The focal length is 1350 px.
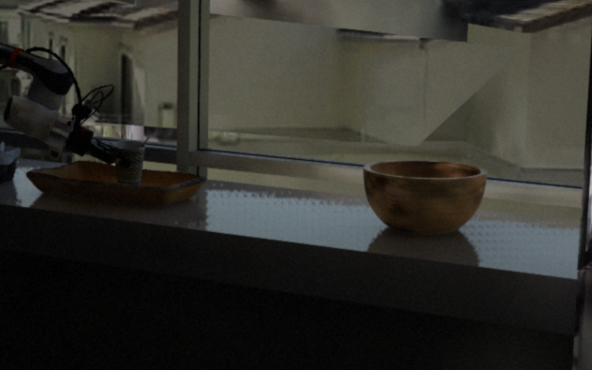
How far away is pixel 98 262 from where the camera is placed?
332.4cm

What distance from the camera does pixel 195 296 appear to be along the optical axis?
3.879 meters

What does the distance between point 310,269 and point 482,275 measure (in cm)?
41.1

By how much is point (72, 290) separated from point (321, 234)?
1204 millimetres

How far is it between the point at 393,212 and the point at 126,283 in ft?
3.728

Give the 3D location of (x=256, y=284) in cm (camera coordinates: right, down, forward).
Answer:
(-9.1, 23.0, 311.8)

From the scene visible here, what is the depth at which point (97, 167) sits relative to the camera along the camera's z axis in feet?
12.344

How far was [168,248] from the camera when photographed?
3220mm

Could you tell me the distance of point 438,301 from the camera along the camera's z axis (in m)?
2.907

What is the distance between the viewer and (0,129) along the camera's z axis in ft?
14.671

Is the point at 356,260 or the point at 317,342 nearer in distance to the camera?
the point at 356,260

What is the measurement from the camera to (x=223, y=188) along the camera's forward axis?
147.81 inches

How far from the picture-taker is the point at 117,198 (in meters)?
3.477

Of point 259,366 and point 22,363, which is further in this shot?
point 22,363

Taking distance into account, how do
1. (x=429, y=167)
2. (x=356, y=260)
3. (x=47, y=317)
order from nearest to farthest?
(x=356, y=260), (x=429, y=167), (x=47, y=317)

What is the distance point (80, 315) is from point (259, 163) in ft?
2.371

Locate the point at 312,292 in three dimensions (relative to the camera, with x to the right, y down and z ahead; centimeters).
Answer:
(3.7, 24.4, 305.1)

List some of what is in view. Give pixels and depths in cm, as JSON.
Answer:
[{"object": "wooden tray", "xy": [76, 176], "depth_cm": 374.9}, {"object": "paper cup", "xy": [131, 155], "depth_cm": 353.5}, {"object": "wooden bowl", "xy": [418, 187], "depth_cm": 310.0}]
